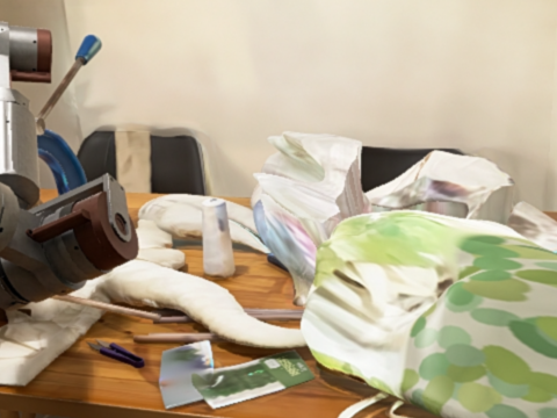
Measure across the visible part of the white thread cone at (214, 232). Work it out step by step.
Actual span ≈ 12.4 cm
Endpoints: (210, 198), (220, 279)
Span in the image = √((220 − 210)² + (279 − 198)²) = 82 px
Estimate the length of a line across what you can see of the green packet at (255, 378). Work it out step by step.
Actual span ≈ 13.6 cm
Endpoints: (198, 392), (307, 366)
Span in the image = √((307 − 198)² + (392 − 366)²) = 112 px
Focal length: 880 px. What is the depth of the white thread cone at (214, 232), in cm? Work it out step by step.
Distance from the camera = focal length × actual span ÷ span in the image = 880 × 12.4 ÷ 82 = 133.1 cm
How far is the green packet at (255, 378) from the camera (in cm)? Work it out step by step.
Distance from the camera = focal length × actual span ÷ span in the image = 880 × 13.6 ÷ 112 = 106.9 cm
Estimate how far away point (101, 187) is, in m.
0.884
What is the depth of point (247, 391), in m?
1.003
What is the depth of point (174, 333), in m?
1.143
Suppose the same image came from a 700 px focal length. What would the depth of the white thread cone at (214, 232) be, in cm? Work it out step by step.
Distance from the camera = focal length × actual span ÷ span in the image = 700 × 12.4 ÷ 82 = 105.9 cm
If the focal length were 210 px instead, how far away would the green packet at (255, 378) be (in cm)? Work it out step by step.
Distance from the camera = focal length × actual span ÷ span in the image = 210 × 13.6 ÷ 112 = 25.5 cm
